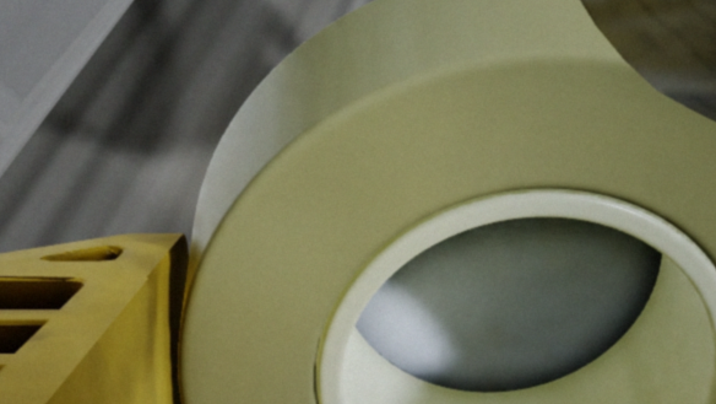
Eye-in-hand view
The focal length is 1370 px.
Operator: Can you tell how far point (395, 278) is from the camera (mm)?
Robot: 124 mm.
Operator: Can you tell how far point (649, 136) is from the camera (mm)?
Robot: 98 mm.
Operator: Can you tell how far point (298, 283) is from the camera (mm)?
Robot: 103 mm.
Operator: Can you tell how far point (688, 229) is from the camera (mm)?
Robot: 102 mm.
